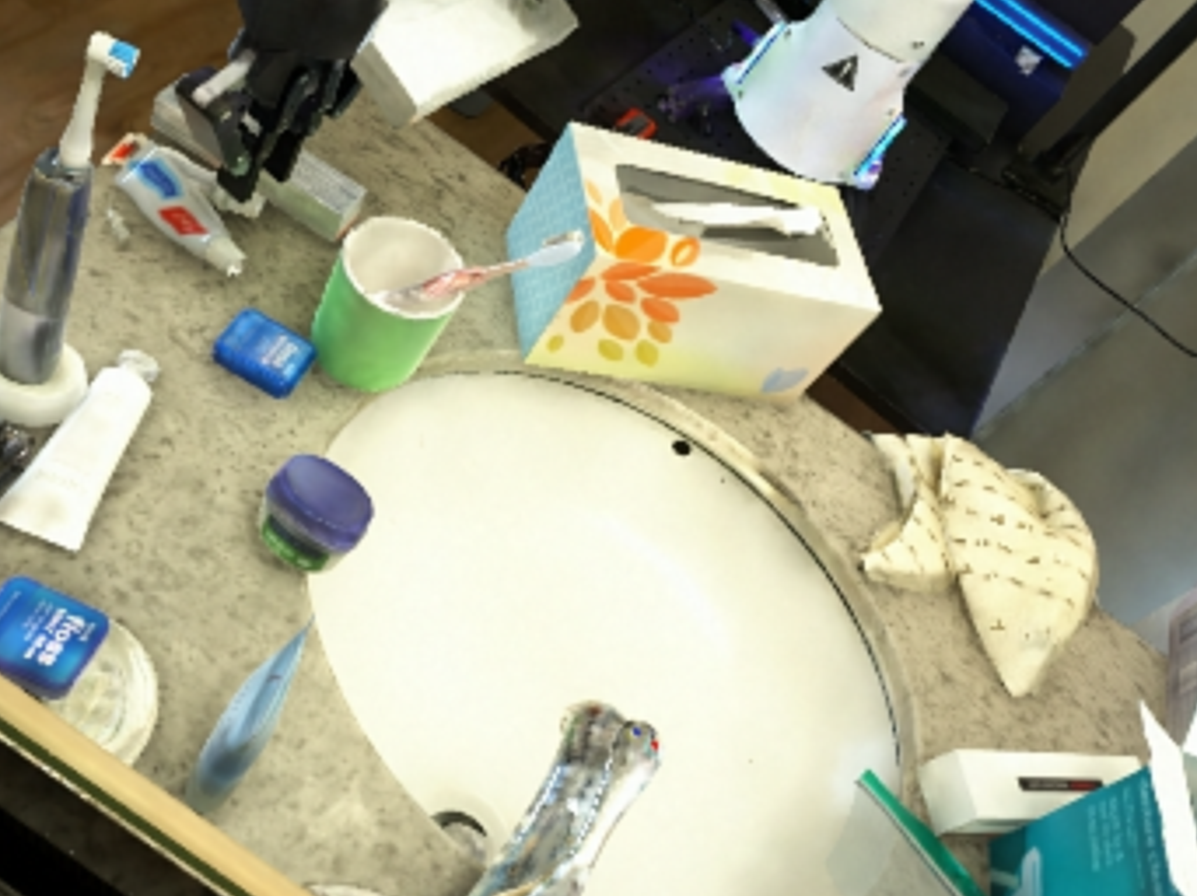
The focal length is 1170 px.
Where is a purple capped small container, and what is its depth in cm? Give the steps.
Location: (295, 512)
Endpoints: (273, 552), (349, 476)
Apparent size = sqrt((349 - 273)^2 + (552 - 476)^2) = 107 px
Real size ≈ 5.9 cm
Depth = focal length * real size / apparent size = 1170 * 5.9 / 107 = 64.5 cm
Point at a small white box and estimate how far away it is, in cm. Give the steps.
Location: (950, 789)
Endpoints: (1029, 753), (1029, 822)
Apparent size = 822 - 753 = 69 px
Real size ≈ 4.2 cm
Depth = focal length * real size / apparent size = 1170 * 4.2 / 69 = 71.2 cm
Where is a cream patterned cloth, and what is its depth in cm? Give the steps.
Location: (1002, 526)
Endpoints: (885, 468), (1078, 629)
Apparent size = sqrt((1078 - 885)^2 + (629 - 468)^2) = 251 px
Real size ≈ 17.4 cm
Depth = focal length * real size / apparent size = 1170 * 17.4 / 251 = 81.1 cm
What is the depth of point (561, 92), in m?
1.095
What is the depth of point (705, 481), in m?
0.879
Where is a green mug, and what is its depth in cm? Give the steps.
Location: (365, 330)
Endpoints: (332, 375), (430, 228)
Apparent size = sqrt((430 - 332)^2 + (375 - 228)^2) = 177 px
Real size ≈ 10.6 cm
Depth = focal length * real size / apparent size = 1170 * 10.6 / 177 = 70.1 cm
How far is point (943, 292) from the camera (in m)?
1.181
